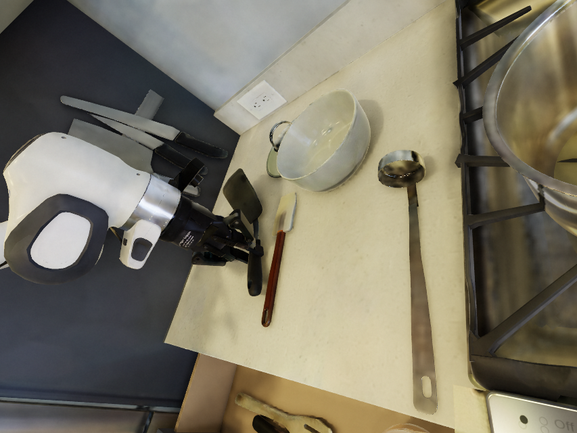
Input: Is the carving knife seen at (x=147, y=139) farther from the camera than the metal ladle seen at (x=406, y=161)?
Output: Yes
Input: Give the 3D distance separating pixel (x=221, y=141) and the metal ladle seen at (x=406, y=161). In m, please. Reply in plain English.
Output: The Euclidean distance from pixel (x=221, y=141) to the metal ladle seen at (x=406, y=161) measures 0.669 m.
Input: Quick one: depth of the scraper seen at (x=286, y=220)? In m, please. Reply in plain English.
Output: Measured from the camera, the scraper seen at (x=286, y=220) is 0.549 m away.
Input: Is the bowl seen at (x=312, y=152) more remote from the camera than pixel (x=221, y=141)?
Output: No
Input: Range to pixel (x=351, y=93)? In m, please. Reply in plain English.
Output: In camera coordinates, pixel (x=351, y=93) has a depth of 0.465 m.
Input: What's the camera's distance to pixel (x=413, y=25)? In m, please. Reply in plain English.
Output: The distance between the lens and pixel (x=413, y=25) is 0.543 m.
